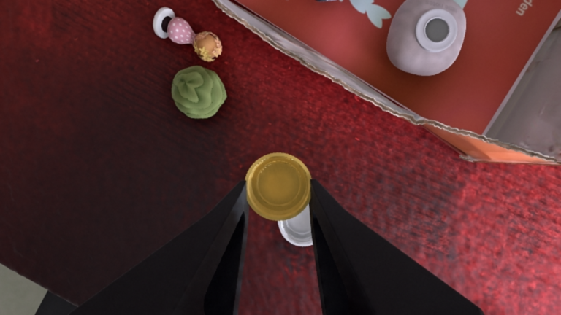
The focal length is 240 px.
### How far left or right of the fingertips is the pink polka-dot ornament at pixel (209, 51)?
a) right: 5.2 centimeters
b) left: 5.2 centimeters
b) left: 5.2 centimeters

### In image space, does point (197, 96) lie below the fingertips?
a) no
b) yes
a) no

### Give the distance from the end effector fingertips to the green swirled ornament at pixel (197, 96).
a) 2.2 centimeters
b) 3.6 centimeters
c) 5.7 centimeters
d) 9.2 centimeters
d) 9.2 centimeters

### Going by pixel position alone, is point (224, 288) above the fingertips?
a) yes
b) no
b) no

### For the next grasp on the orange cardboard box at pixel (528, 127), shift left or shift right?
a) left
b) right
b) right

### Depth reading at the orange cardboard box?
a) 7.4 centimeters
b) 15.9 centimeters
b) 15.9 centimeters

